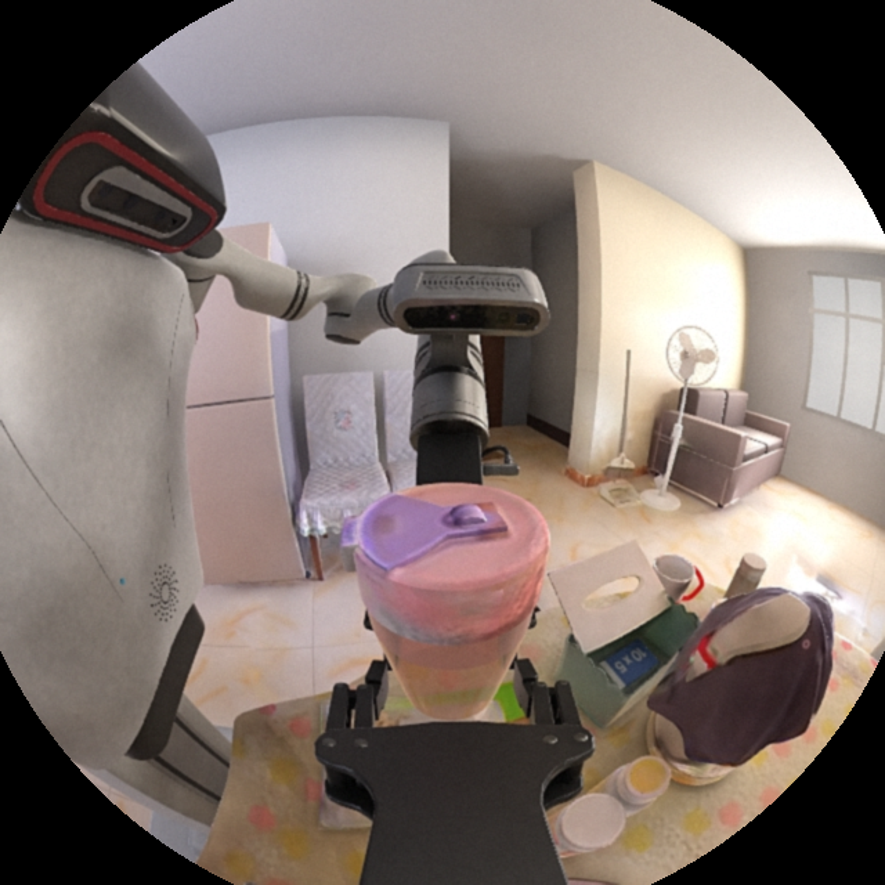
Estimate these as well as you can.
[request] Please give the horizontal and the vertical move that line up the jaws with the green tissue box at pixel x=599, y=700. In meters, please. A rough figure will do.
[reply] Jog 0.16 m right and 0.14 m down.
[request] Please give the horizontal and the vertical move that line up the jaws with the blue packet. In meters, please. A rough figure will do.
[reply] Jog 0.26 m right and 0.14 m down.
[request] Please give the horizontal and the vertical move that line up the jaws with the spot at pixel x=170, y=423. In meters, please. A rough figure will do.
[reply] Jog 0.20 m left and 0.14 m up.
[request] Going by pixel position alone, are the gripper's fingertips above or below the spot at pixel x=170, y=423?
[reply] The gripper's fingertips appear below the spot at pixel x=170, y=423 in the photo.
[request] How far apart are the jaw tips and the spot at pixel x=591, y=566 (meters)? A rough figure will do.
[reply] I estimate 0.31 m.
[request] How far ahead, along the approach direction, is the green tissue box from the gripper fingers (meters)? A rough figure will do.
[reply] I'd say 0.14 m.
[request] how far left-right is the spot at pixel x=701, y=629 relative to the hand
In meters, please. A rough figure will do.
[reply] Roughly 0.25 m right for the spot at pixel x=701, y=629.
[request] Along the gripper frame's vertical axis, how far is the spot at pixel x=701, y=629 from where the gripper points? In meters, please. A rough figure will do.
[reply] The up/down move of the end effector in its own frame that lines it up with the spot at pixel x=701, y=629 is 0.06 m down.
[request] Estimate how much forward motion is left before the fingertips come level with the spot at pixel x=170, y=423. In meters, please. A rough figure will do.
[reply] 0.03 m ahead.
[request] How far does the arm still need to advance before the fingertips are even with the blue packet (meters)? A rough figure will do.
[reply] About 0.22 m along the axis.
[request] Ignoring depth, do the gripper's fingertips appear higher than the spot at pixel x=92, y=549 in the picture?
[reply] No.
